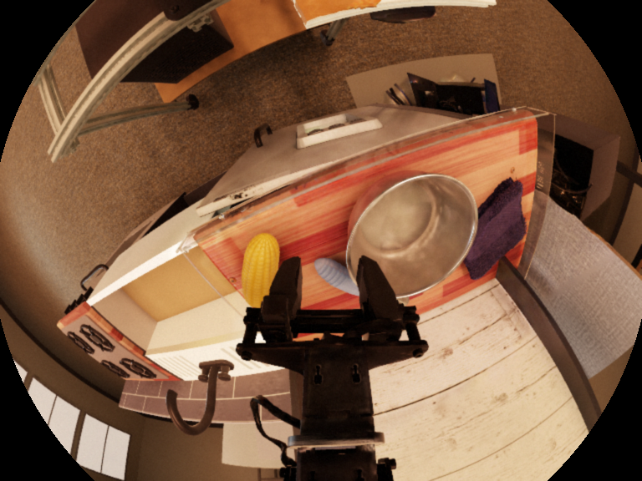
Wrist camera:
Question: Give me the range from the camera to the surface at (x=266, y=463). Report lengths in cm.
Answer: Around 60.3 centimetres

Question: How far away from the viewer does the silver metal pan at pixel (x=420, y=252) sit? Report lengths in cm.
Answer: Around 21.8 centimetres

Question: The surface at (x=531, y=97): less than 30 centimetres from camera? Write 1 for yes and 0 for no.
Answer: 0

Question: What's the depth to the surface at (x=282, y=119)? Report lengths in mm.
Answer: Around 592 millimetres

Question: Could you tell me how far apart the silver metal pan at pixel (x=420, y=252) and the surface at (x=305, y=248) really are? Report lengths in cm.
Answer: Around 11.7 centimetres

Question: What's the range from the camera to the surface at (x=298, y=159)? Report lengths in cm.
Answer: Around 21.4 centimetres

